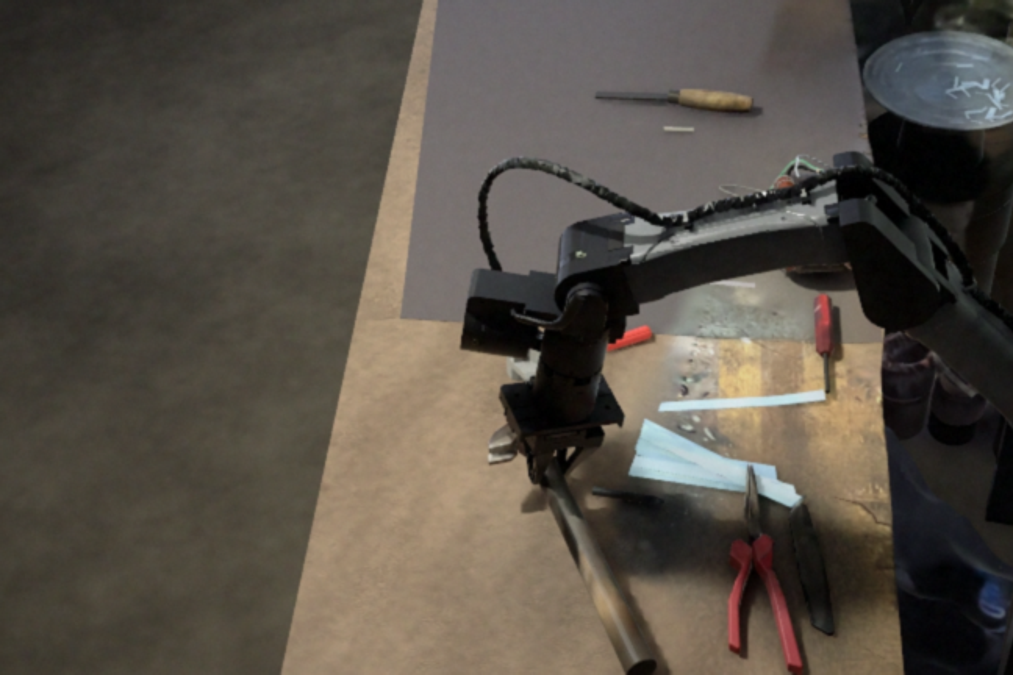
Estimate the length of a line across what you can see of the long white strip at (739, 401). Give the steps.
Physical size ≈ 17.0 cm
Endpoints: (659, 408), (825, 395)
Apparent size = √((825 - 659)² + (408 - 395)²) = 167 px
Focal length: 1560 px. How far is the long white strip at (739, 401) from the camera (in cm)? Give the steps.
Distance = focal length · physical size / apparent size = 1560 · 17.0 / 167 = 158.8 cm
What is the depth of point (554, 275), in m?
1.340
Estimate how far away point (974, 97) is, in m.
2.484
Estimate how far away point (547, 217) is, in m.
1.830
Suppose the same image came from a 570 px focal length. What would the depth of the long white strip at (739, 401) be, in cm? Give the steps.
Distance = focal length · physical size / apparent size = 570 · 17.0 / 167 = 58.0 cm
